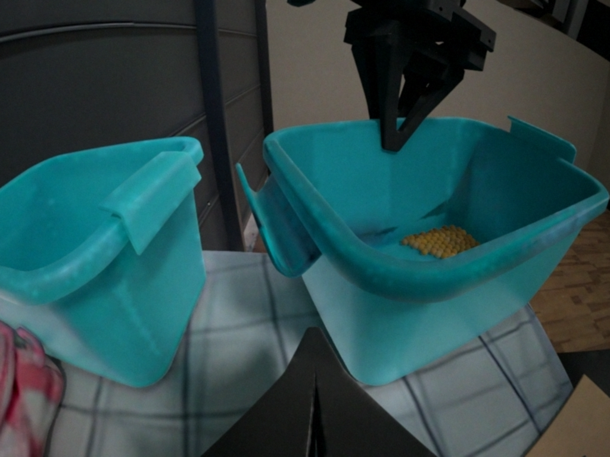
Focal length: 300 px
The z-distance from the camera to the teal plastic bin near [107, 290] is 9.8cm.
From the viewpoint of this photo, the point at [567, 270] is 119.1cm away.
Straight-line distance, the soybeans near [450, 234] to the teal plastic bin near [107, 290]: 25.5cm.
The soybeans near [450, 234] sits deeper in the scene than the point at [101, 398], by 11.5cm.
